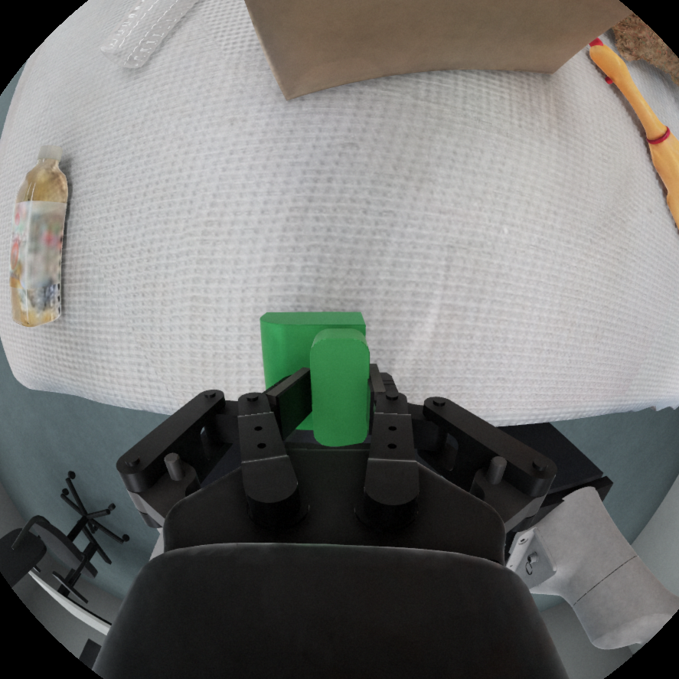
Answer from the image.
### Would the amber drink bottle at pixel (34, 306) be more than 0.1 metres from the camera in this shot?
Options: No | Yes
Yes

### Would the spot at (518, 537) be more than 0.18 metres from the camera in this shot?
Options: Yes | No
Yes

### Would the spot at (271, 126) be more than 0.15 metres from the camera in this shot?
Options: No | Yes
Yes

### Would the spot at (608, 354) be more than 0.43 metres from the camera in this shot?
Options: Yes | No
No

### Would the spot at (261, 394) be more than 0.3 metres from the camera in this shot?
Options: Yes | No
No

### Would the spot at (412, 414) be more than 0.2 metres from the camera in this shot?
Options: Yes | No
No

